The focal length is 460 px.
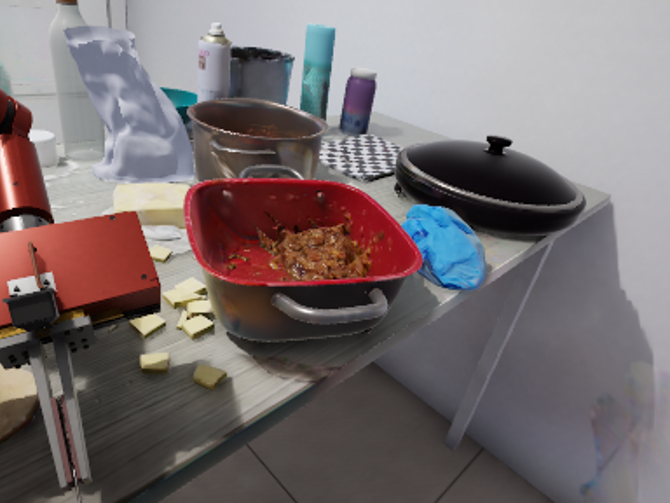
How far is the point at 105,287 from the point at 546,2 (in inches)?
48.19

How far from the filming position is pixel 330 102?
65.89 inches

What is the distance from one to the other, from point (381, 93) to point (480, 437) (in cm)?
122.2

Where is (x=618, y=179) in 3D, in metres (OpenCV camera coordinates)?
(0.673, -0.173, 1.127)

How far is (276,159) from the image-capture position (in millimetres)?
707

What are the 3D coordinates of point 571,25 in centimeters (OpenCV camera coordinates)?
(55.5, -53.2, 110.7)

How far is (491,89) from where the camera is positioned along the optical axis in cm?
127.2

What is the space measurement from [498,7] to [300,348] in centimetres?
112.3

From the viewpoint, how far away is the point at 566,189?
87.1 centimetres

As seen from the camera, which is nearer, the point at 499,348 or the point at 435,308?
the point at 435,308

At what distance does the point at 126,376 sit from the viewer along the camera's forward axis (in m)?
0.414

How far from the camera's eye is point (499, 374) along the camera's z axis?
1493mm

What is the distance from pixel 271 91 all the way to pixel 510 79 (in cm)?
64.9

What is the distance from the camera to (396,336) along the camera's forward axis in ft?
1.784

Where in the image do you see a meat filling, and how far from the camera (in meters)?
(356, 269), 0.592 meters

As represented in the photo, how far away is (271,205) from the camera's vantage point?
628 millimetres

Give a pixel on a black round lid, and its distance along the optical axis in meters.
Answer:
[517,173], 0.845 meters

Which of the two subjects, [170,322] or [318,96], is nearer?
[170,322]

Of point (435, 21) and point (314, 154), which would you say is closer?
point (314, 154)
